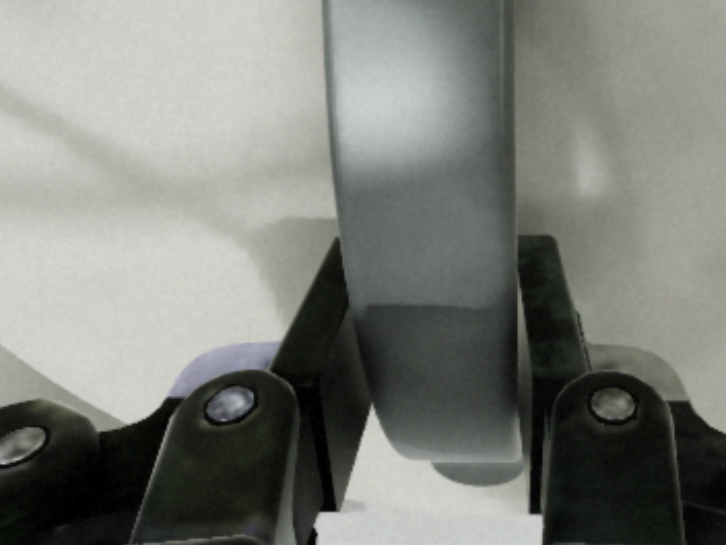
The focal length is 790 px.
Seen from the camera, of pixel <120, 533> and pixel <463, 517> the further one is pixel <463, 517>.
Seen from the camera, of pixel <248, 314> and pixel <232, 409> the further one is pixel <248, 314>.
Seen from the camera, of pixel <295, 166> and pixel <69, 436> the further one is pixel <295, 166>.
